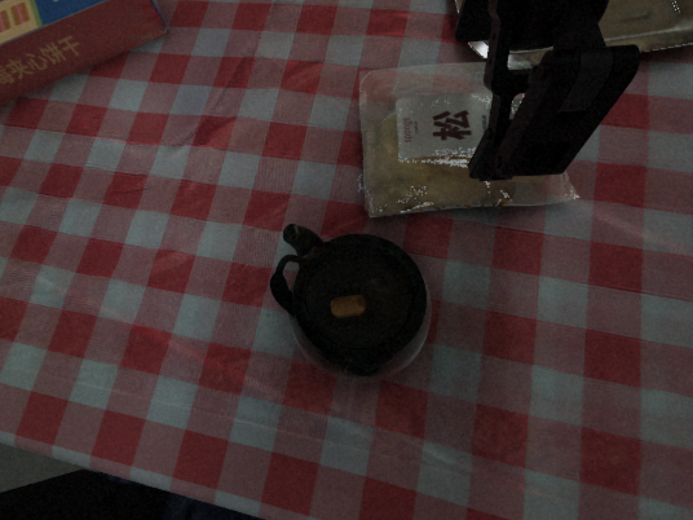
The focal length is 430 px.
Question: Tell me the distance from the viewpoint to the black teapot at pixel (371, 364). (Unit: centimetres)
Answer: Maybe 23.3 centimeters.

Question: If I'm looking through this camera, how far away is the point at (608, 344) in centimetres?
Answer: It's 29.8 centimeters away.

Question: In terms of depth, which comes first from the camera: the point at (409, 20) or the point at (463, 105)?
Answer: the point at (463, 105)

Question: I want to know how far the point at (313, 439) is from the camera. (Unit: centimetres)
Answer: It's about 28.0 centimeters away.

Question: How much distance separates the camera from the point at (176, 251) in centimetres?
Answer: Somewhere near 31.7 centimeters.

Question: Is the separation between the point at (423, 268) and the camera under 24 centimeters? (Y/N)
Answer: N

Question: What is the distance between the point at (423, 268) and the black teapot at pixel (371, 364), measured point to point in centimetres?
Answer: Roughly 10.2 centimeters in a straight line.

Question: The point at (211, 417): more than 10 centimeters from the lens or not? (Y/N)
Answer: Y

